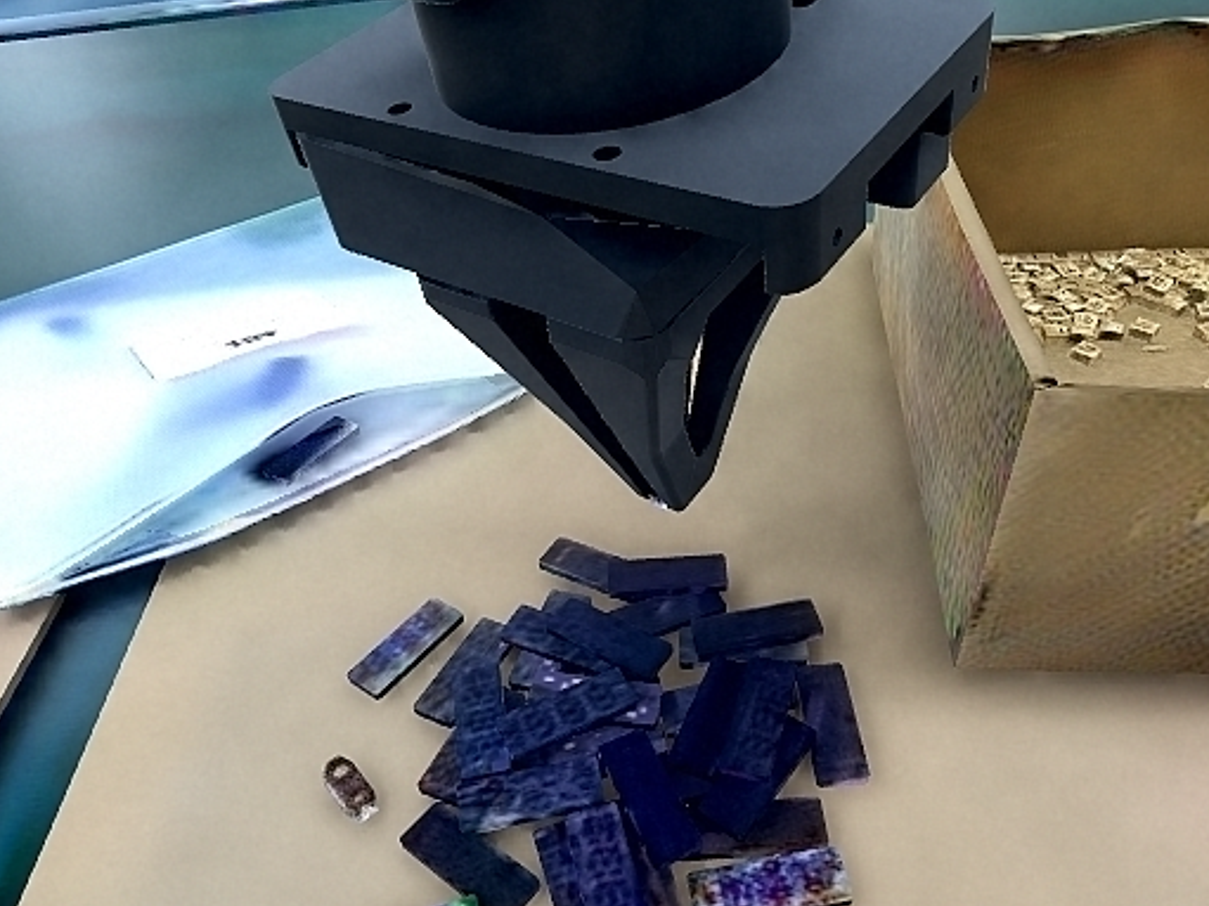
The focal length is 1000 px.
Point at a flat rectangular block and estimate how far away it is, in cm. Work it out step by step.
Position in the image: (824, 869)
Edge pixels: (690, 903), (846, 874)
Size in pixels = √((846 − 690)² + (903 − 874)²) = 159 px
Physical size ≈ 2.8 cm
Depth = focal length × physical size ÷ size in pixels = 1000 × 2.8 ÷ 159 = 17.6 cm
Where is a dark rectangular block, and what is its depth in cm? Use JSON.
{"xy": [781, 819], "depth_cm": 18.6}
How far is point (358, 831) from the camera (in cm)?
19.5
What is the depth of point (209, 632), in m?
0.239
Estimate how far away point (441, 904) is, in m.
0.182
